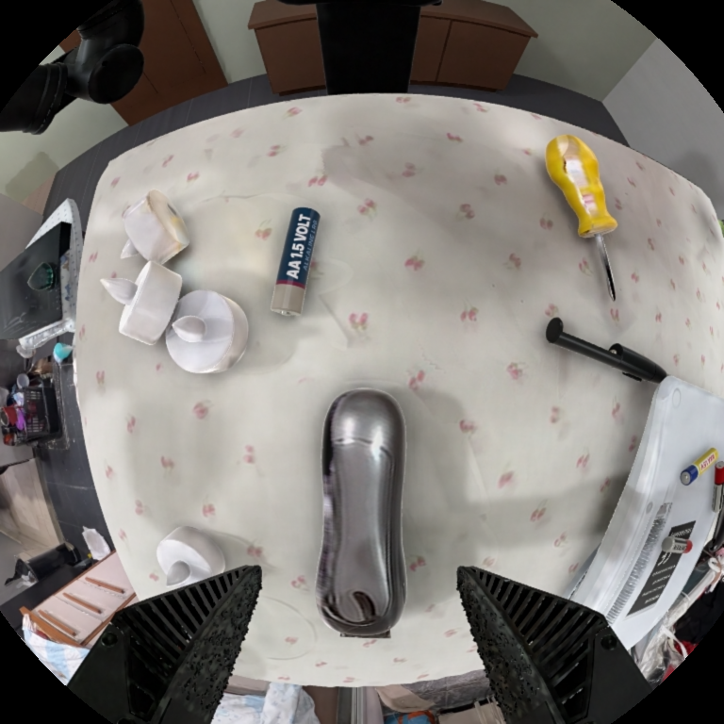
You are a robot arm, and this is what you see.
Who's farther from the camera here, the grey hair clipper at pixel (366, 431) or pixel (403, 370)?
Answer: Farther: pixel (403, 370)
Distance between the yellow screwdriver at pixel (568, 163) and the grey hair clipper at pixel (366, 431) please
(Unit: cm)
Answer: I'd say 17.3 cm.
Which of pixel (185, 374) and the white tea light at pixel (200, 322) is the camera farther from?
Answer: I'd go with pixel (185, 374).
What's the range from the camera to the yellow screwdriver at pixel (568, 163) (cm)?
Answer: Maybe 11.2 cm.
